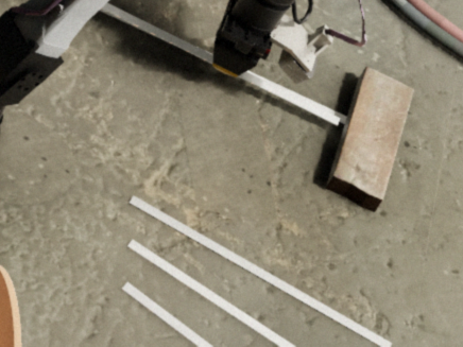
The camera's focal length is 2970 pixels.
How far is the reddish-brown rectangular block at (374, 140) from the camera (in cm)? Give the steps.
Actual size ≈ 7.3 cm
Edge pixels: (343, 131), (397, 147)
Size in the image = √((397 - 343)² + (147 - 131)²) = 56 px
Depth = focal length · actual size / size in the image = 2970 · 7.3 / 56 = 387.2 cm
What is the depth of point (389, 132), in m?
3.789
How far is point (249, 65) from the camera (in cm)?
369.2
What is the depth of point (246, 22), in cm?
365.9
